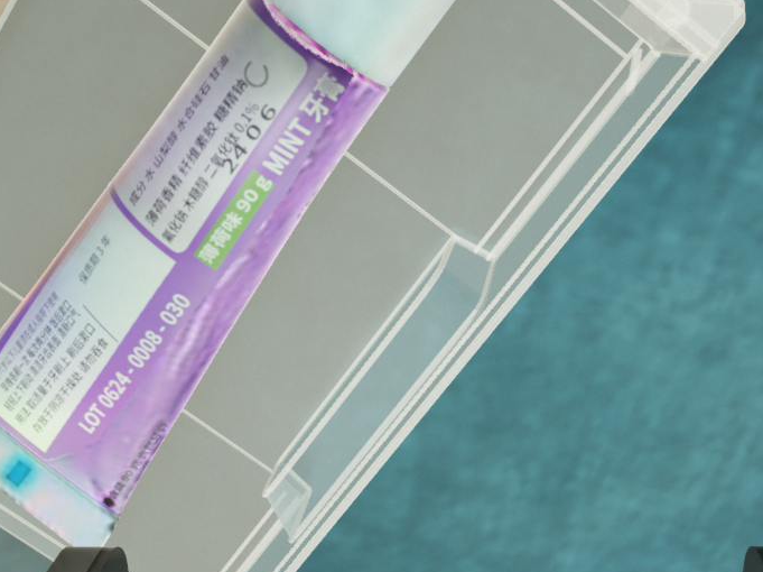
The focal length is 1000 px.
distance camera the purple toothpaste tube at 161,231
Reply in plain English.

198 mm, roughly.

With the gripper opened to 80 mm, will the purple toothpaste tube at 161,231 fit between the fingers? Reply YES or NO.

YES

